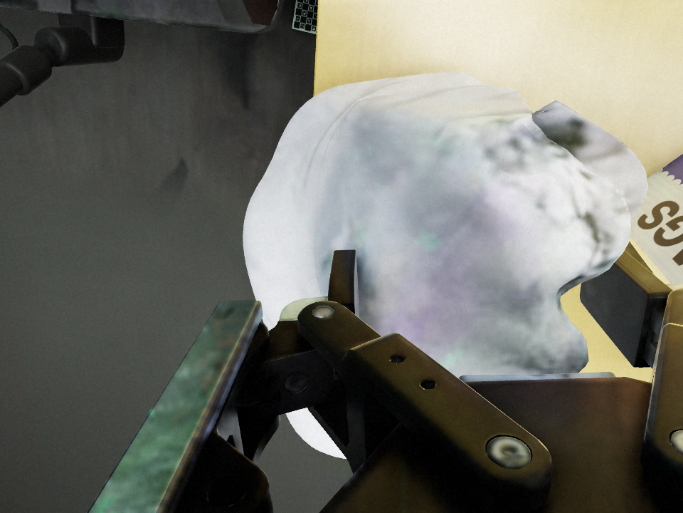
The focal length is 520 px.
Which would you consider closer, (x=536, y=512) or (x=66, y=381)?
(x=536, y=512)

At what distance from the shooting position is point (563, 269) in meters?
0.112

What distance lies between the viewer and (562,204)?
4.22 inches

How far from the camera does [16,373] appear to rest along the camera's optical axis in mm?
1611

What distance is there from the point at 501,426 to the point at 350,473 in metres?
1.515

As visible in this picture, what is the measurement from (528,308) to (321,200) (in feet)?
0.353

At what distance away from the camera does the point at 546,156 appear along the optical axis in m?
0.111

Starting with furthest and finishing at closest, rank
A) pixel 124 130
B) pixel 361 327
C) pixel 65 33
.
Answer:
pixel 124 130 → pixel 65 33 → pixel 361 327

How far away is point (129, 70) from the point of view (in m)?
1.150

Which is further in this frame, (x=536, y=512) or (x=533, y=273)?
(x=533, y=273)

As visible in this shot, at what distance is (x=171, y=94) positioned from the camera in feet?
3.771

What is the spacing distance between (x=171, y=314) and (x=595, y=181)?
138.6cm

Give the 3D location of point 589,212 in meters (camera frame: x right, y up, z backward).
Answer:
(0.054, 0.010, -0.111)

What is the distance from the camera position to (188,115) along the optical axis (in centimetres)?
116.0

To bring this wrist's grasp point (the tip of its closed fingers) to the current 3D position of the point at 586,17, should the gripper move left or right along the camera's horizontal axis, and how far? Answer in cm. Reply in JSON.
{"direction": "right", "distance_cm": 10.1}

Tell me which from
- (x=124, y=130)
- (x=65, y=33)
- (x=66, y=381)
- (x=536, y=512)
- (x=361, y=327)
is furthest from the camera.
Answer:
(x=66, y=381)

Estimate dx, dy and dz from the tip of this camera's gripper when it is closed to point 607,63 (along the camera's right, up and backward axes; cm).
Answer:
(11.7, 11.6, -13.2)

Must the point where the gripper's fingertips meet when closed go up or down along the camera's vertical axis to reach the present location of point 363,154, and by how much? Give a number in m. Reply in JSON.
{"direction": "up", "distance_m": 0.033}

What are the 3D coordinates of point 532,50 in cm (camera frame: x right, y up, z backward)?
(11.5, 12.4, -30.8)

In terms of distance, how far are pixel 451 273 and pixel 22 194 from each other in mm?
1481

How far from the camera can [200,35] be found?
108.6 centimetres

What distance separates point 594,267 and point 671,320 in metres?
0.019

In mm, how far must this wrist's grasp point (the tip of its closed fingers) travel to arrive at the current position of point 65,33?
333

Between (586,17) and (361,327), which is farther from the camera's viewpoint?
(586,17)

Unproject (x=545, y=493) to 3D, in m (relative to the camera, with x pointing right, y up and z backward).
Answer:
(0.027, -0.032, -0.068)

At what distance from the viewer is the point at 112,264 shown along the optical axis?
4.488 ft

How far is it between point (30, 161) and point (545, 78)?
1.334 meters
